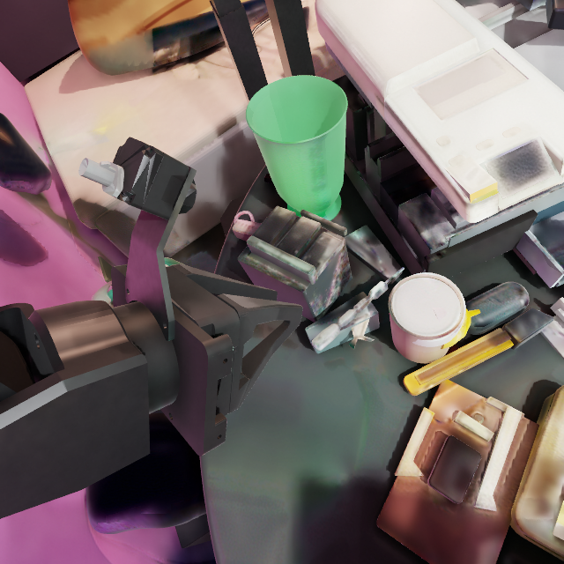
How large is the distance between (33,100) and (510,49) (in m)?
1.999

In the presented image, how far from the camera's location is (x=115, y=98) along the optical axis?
1.469 m

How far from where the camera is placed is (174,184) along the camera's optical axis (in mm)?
158

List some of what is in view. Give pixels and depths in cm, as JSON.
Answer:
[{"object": "green cup", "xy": [290, 108], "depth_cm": 34.4}, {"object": "yellow utility knife", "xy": [536, 318], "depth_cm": 29.4}, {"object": "dark ridged block", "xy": [286, 250], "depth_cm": 31.1}, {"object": "lumpy segmented rod", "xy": [331, 333], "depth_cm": 30.7}, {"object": "grey rectangular block", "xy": [371, 319], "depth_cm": 31.4}, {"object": "reddish-brown rectangular holder", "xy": [451, 482], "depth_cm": 24.9}]

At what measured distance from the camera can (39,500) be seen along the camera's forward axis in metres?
0.140

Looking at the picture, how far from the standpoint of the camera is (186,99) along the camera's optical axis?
133.2 cm

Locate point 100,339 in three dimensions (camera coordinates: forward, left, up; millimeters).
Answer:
(153, 75, -24)

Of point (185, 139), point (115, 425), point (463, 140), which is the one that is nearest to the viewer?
point (115, 425)

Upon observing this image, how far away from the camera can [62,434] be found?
0.136m

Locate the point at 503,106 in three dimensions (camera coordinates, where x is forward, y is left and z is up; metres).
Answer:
(0.237, -0.141, 0.112)

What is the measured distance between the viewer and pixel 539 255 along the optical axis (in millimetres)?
305

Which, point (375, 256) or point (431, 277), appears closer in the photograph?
point (431, 277)

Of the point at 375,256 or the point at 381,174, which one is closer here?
the point at 381,174

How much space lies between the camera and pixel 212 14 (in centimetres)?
142.2

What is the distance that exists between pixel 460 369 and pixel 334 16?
30.2 centimetres

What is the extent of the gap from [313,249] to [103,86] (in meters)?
1.652

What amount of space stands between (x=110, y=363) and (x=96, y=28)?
177.9 centimetres

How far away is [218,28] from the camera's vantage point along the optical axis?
1406mm
